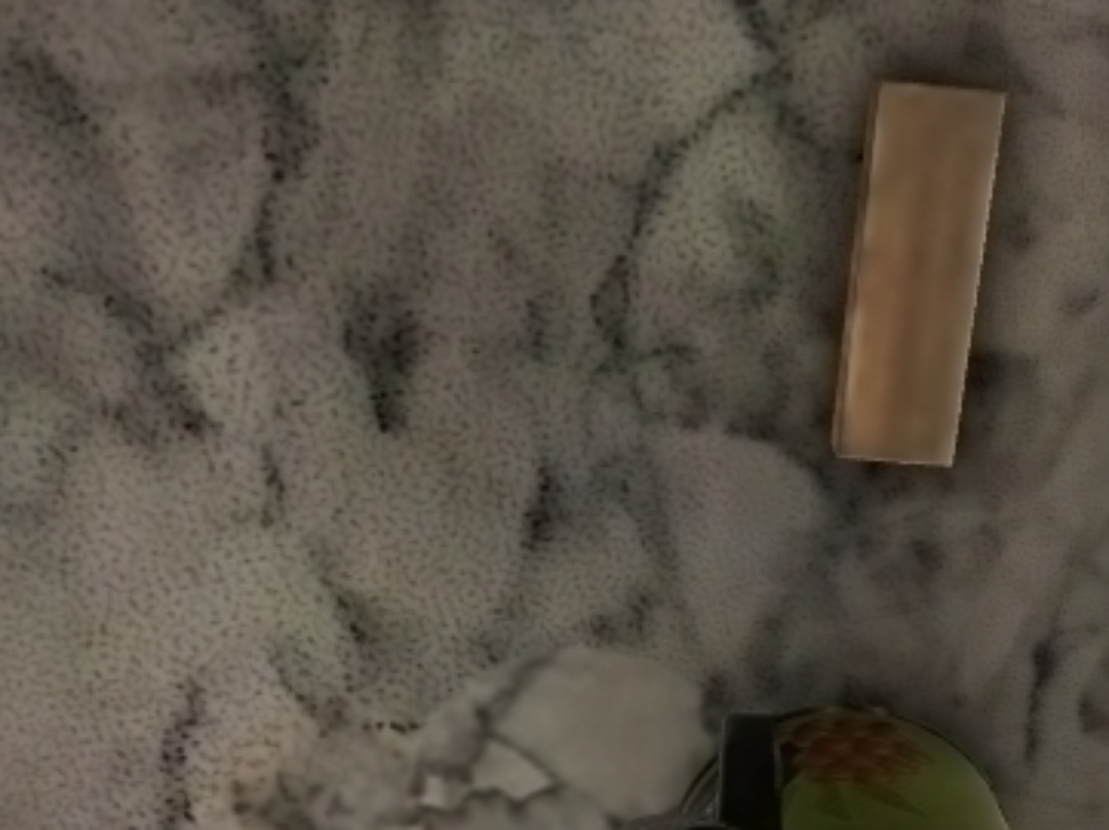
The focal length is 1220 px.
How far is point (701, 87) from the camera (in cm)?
25.1
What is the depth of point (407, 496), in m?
0.277
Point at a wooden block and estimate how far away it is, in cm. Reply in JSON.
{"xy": [947, 192], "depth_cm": 24.3}
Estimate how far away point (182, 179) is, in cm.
25.7
